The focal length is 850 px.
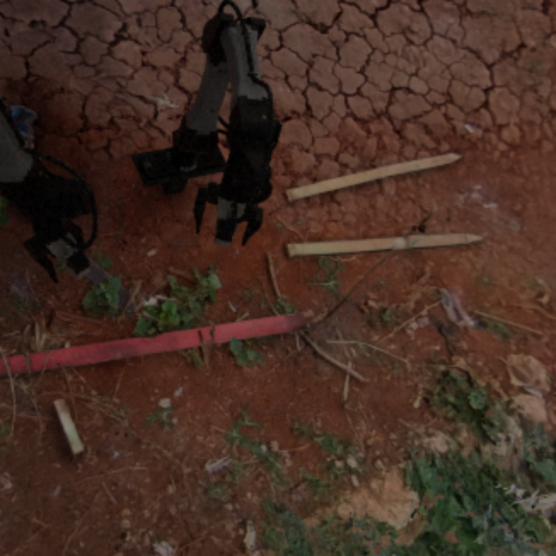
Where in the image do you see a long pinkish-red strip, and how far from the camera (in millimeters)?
[227,331], 1903 millimeters

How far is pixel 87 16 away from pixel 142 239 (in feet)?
2.232

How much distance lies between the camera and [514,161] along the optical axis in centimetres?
256.0

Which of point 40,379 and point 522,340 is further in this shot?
point 522,340

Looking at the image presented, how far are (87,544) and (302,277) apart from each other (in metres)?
0.784

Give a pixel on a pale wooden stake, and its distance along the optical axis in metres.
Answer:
(394,244), 2.220 metres

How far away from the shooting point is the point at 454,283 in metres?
2.265

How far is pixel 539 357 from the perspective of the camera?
2.273 m

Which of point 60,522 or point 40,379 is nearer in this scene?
point 60,522

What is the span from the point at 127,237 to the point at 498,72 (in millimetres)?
1395

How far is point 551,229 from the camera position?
2.536 metres

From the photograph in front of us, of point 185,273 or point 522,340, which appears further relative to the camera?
point 522,340

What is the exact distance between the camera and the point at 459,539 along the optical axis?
1.913m

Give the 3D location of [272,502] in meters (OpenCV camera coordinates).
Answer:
(-0.009, 0.435, 1.753)

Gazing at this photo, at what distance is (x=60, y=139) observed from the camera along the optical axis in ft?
6.470

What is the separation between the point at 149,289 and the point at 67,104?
510mm

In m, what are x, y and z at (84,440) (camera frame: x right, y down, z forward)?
(-0.365, 0.301, 1.679)

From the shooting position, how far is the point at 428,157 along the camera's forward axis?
2412mm

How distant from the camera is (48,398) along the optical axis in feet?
5.563
